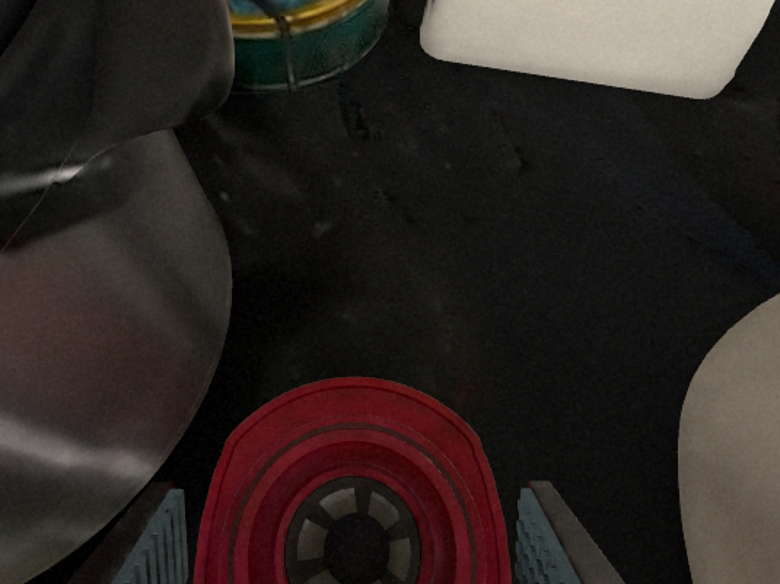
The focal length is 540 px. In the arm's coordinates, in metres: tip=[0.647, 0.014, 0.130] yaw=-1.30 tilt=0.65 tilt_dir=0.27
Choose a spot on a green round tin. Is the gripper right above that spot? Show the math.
Green round tin: at (340, 24)
Going straight down, the gripper lands at: (357, 525)
Gap right in the picture ≈ -0.011 m
Gap up in the picture ≈ 0.274 m
Picture right, in the arm's axes = (cos(yaw), sin(yaw)) = (cos(-1.30), sin(-1.30)) = (0.267, -0.964)
Picture up, in the arm's axes = (-sin(yaw), cos(yaw)) = (0.964, 0.267)
Move = gap right × picture right + gap up × picture up = -0.011 × (0.267, -0.964) + 0.274 × (0.964, 0.267) = (0.261, 0.084) m
Target = tip + move = (0.647, 0.014) + (0.261, 0.084) = (0.908, 0.098) m
Distance to move = √(0.261² + 0.084²) = 0.274 m
Lined up (within 0.02 m)? 0.274 ≥ 0.02, so no
